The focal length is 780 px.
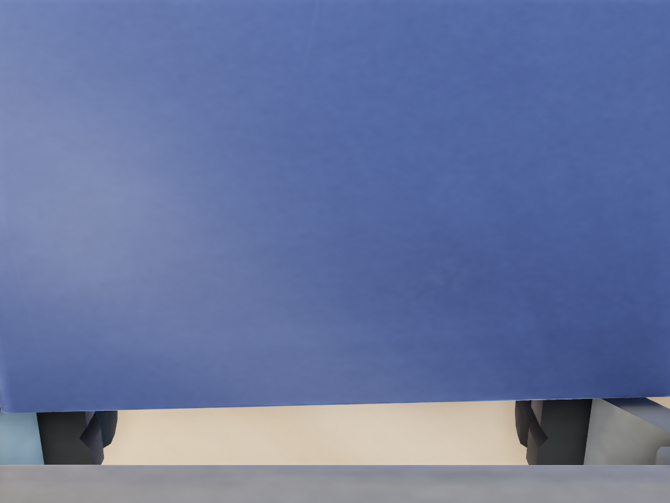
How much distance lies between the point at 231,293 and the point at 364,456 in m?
0.073

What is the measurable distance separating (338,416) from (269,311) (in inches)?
2.35

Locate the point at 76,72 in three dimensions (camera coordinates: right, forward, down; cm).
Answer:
(-3.5, 10.6, -2.4)

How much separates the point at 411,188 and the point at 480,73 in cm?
1.8

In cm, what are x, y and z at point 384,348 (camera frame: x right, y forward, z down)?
(0.8, 12.1, 1.5)

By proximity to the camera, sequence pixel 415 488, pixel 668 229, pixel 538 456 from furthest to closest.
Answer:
pixel 538 456 → pixel 668 229 → pixel 415 488

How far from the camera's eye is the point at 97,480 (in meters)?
0.095

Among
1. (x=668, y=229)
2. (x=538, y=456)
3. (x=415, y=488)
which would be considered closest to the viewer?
(x=415, y=488)

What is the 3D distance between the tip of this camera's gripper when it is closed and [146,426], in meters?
0.044

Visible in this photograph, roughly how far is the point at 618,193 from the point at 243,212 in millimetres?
54

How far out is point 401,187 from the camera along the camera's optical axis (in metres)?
0.112

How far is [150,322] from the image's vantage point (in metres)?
0.119

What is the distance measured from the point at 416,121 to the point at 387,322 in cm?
3.1

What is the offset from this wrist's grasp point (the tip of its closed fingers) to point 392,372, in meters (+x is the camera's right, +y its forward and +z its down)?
(0.013, -0.029, -0.006)

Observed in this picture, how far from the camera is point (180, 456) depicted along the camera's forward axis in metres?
0.174

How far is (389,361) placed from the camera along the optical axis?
4.80 inches

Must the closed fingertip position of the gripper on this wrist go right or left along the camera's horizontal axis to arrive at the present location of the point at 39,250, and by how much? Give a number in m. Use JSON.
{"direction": "left", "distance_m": 0.040}

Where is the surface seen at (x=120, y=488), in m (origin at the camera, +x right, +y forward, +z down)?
(-0.025, 0.092, 0.028)

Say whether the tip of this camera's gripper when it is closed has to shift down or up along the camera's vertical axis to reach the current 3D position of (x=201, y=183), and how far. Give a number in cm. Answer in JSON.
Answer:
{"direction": "up", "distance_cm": 3.5}

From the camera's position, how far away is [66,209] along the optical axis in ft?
0.369

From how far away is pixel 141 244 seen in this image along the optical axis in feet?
0.376

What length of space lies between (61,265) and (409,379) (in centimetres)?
5.6

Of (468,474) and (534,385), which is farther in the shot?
(534,385)

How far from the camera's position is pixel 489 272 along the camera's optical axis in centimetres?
11.7

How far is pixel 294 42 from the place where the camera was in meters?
0.105

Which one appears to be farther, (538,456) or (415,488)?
(538,456)
